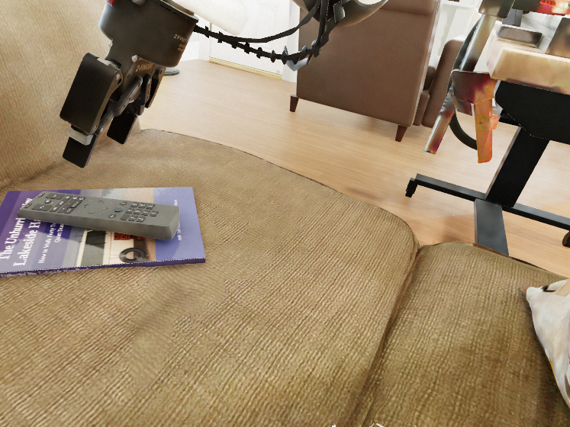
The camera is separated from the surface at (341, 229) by 52.8 cm.
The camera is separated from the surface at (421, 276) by 51.6 cm.
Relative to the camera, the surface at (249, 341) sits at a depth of 34.9 cm.
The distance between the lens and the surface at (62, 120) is 58.5 cm.
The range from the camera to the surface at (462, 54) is 94.8 cm.
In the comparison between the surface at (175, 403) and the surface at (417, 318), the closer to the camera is the surface at (175, 403).
